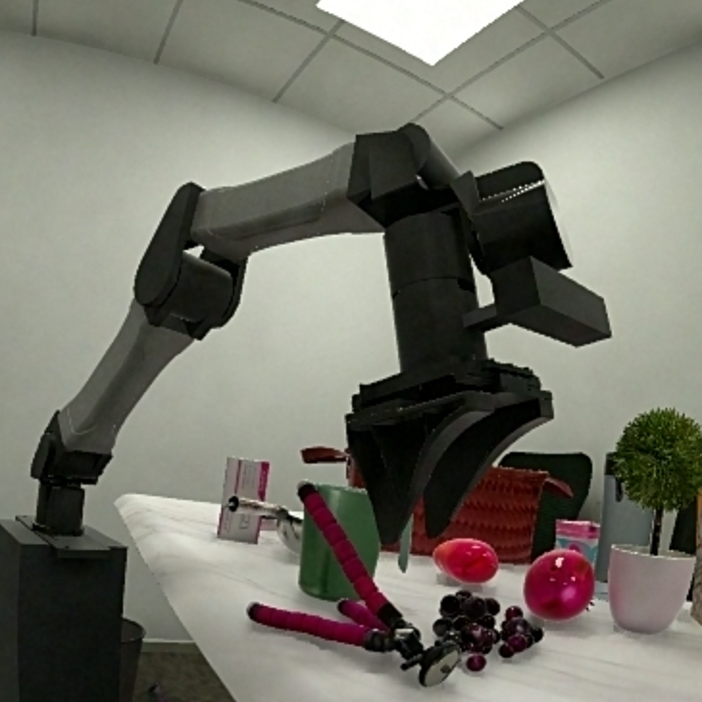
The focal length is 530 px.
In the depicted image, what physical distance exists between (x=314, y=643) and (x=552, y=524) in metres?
1.358

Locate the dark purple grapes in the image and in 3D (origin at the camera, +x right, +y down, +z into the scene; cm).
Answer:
(458,622), at (8.4, 20.4, 36.1)

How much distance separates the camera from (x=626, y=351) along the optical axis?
61.80 inches

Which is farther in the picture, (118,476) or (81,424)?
(118,476)

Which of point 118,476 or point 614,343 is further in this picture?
point 118,476

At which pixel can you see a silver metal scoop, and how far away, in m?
[293, 535], 0.669 m

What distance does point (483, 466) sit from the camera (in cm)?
33.0

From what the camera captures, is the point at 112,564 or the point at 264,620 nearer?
the point at 264,620

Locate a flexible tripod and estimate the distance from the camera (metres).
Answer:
[372, 620], 0.360 metres

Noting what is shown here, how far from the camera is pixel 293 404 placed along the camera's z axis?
2.248m

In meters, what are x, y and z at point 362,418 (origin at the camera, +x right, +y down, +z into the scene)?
(0.007, 0.041, 0.318)

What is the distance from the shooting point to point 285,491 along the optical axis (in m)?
2.175

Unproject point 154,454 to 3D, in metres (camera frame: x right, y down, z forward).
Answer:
(-0.759, 0.385, 1.920)

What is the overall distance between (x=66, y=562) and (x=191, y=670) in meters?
1.527

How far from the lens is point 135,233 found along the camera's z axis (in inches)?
78.48

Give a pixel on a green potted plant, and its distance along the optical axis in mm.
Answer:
(637, 581), 434 mm

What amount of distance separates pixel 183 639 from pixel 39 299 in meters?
1.471

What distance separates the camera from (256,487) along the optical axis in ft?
2.516

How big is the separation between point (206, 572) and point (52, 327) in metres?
1.624

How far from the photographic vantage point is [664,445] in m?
0.474

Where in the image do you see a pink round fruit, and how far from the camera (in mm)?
(572, 579), 449 mm

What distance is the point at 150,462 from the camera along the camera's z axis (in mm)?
1908
